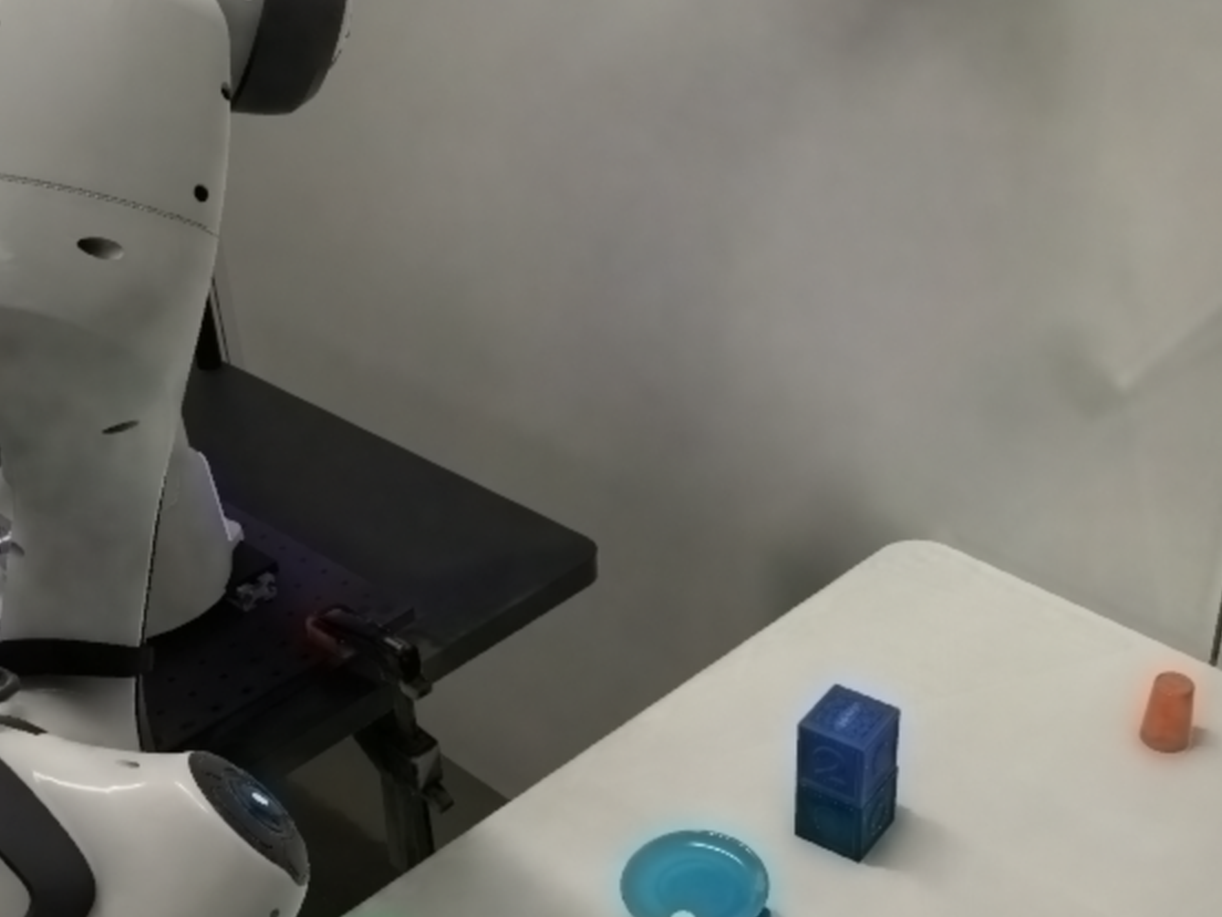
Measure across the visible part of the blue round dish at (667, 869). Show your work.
True span: about 9.9 cm
Opposite edges: (622, 870), (767, 896)
Span in the image = sqrt((767 - 622)^2 + (896 - 870)^2) = 147 px
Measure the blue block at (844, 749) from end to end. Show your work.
True span: about 7.4 cm
Opposite edges: (827, 794), (865, 695)
Span in the image = sqrt((865 - 827)^2 + (794 - 695)^2) = 106 px
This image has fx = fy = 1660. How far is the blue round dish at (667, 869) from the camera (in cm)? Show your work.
Depth = focal length * true span / span in the image = 1660 * 9.9 / 147 = 111.8 cm
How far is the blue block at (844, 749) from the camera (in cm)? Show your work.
Depth = focal length * true span / span in the image = 1660 * 7.4 / 106 = 115.9 cm
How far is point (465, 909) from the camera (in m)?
1.143
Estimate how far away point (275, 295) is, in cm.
218.0
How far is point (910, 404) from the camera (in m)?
1.495
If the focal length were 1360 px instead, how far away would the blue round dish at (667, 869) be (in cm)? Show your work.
Depth = focal length * true span / span in the image = 1360 * 9.9 / 147 = 91.6 cm
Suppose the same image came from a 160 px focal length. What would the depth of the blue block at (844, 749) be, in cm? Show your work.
Depth = focal length * true span / span in the image = 160 * 7.4 / 106 = 11.2 cm
